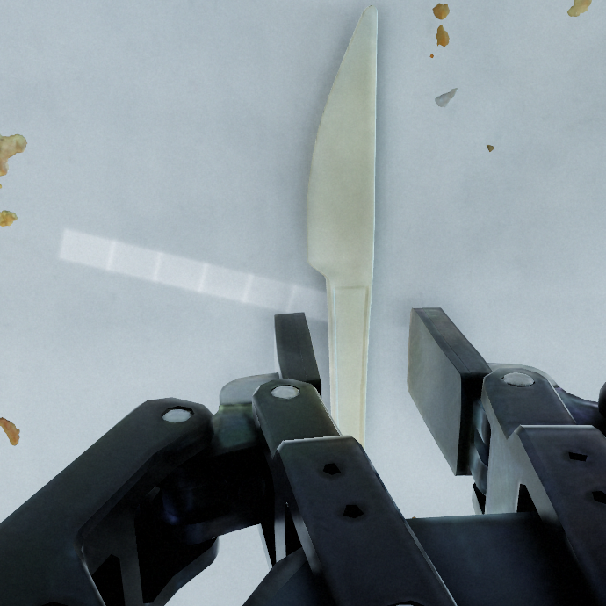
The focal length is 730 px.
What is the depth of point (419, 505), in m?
0.212
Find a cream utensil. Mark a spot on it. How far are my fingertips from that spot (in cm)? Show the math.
Where the fingertips would meet: pixel (355, 351), depth ≈ 17.2 cm
Cream utensil: pixel (339, 225), depth ≈ 17.8 cm
Forward = object depth - fingertip depth = 17.8 - 17.2 = 0.6 cm
Right of the fingertips ≈ -0.3 cm
Down from the fingertips ≈ -3.0 cm
Straight-line distance = √(forward² + right² + down²) = √(0.6² + (-0.3)² + (-3.0)²) = 3.1 cm
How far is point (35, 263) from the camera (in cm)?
18.0
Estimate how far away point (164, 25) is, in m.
0.163
